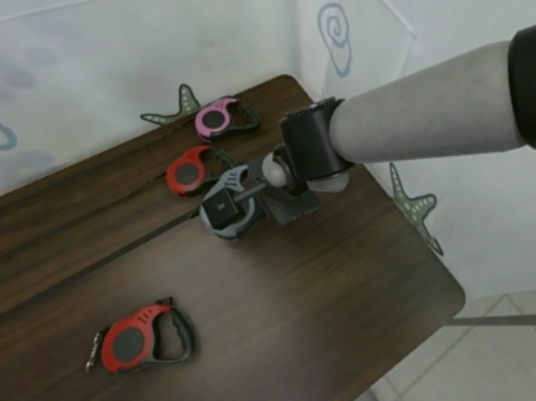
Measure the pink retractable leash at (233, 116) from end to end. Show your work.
True span ≈ 12.3 cm
Edges: (195, 127), (255, 111)
Span in the image = √((255 − 195)² + (127 − 111)²) = 62 px
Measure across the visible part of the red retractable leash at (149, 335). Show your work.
True span ≈ 14.6 cm
Edges: (92, 350), (191, 325)
Span in the image = √((191 − 92)² + (350 − 325)²) = 102 px
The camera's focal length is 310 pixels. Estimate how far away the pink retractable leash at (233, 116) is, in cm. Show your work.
Depth = focal length × true span ÷ span in the image = 310 × 12.3 ÷ 62 = 61.5 cm
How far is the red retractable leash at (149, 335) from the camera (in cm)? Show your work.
Depth = focal length × true span ÷ span in the image = 310 × 14.6 ÷ 102 = 44.4 cm
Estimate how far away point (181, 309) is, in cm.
50.6
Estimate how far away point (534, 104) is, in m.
0.14
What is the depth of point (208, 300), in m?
0.51
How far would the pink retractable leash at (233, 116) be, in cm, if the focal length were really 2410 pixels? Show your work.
Depth = focal length × true span ÷ span in the image = 2410 × 12.3 ÷ 62 = 478.1 cm
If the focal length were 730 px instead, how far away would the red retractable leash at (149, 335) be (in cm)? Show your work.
Depth = focal length × true span ÷ span in the image = 730 × 14.6 ÷ 102 = 104.5 cm
